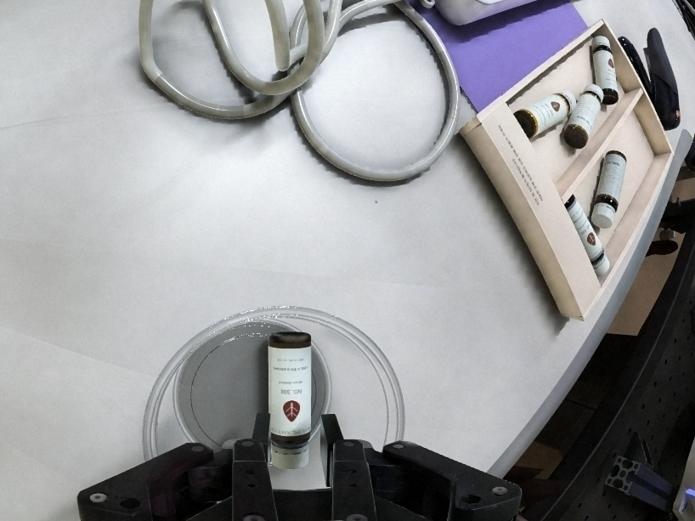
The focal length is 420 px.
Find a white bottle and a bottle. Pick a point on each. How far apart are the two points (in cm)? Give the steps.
White bottle: pixel (293, 345), depth ~ 21.5 cm
Bottle: pixel (602, 68), depth ~ 31.6 cm
Gap in the image plane ~ 39.9 cm
Depth gap = 31.6 - 21.5 = 10.1 cm
Total distance = sqrt(gap in the image plane**2 + depth gap**2) = sqrt(39.9**2 + 10.1**2) = 41.2 cm
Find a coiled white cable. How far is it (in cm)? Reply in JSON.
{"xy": [290, 84], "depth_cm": 21.3}
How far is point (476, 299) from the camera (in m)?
0.276
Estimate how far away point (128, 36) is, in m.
0.234
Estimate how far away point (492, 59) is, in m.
0.299
